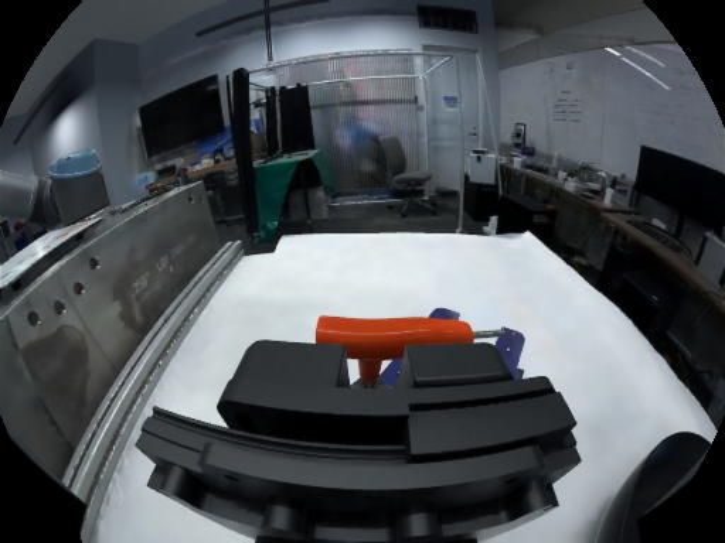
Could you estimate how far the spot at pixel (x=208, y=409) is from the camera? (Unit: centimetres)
24.6 cm, roughly.
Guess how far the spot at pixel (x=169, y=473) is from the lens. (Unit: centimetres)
The depth is 2.7 cm.
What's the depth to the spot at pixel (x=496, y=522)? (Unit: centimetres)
Roughly 2.7 cm from the viewpoint.
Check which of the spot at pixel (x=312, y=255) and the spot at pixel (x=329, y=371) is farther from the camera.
The more distant is the spot at pixel (x=312, y=255).
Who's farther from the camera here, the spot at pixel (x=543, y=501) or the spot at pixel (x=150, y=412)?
That would be the spot at pixel (x=150, y=412).
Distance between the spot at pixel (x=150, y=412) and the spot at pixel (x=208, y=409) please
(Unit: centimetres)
About 9.3 cm apart.
